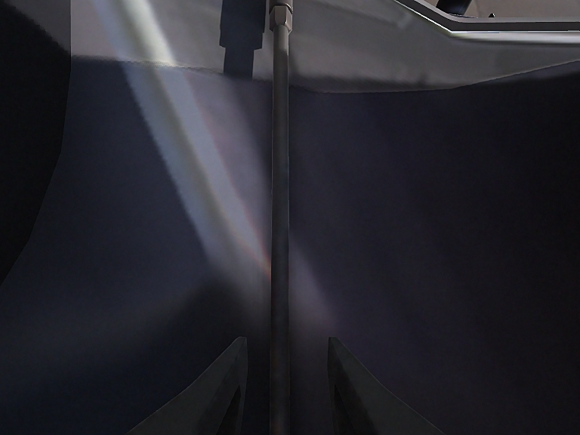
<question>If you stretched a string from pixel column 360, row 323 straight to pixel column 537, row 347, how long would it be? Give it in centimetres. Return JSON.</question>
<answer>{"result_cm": 8.7}</answer>
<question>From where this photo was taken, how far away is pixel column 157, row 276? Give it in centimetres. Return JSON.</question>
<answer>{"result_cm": 12.0}</answer>
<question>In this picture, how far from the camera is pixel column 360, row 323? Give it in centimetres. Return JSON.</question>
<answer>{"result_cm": 13.3}</answer>
